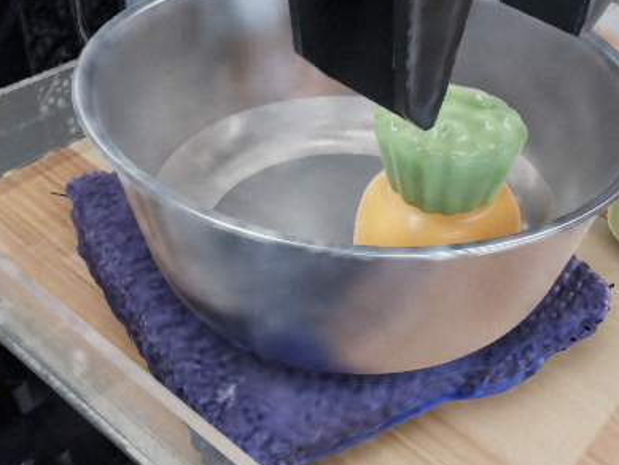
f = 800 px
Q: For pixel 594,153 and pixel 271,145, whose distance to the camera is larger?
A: pixel 271,145
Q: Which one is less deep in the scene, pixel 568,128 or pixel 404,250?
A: pixel 404,250
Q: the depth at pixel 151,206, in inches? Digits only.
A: 5.8
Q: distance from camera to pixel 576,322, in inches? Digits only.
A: 7.3
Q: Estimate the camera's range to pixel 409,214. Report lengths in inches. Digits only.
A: 6.5
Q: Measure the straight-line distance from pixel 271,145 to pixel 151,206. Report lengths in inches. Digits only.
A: 3.4
